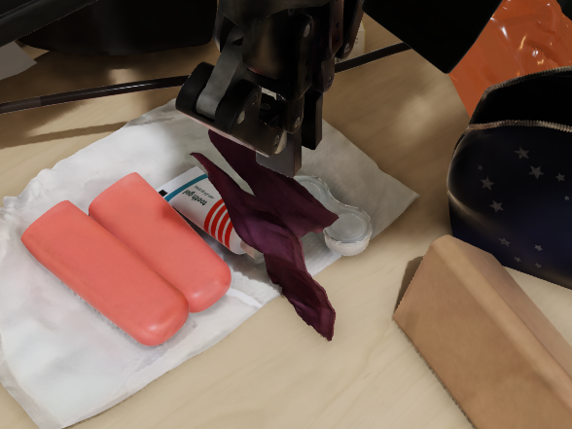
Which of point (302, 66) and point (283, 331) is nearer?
point (302, 66)

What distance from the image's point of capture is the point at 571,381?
515 mm

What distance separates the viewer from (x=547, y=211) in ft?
1.90

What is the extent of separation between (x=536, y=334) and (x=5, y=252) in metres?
0.31

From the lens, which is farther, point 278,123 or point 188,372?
point 188,372

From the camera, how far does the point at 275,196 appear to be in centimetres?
52.6

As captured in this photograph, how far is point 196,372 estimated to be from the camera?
593 millimetres

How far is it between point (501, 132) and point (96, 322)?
257mm

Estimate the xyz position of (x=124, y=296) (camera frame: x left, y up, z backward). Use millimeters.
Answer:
(93, -47, -599)

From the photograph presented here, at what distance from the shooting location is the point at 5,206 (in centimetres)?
65.7

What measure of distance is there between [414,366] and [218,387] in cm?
11.2

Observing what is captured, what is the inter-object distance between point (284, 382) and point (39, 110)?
0.906 ft

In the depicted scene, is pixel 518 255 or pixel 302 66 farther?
pixel 518 255

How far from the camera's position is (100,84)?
74.0cm

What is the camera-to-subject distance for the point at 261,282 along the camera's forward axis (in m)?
0.63

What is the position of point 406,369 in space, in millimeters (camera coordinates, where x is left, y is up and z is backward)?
(-68, -88, -592)

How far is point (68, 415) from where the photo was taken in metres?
0.56
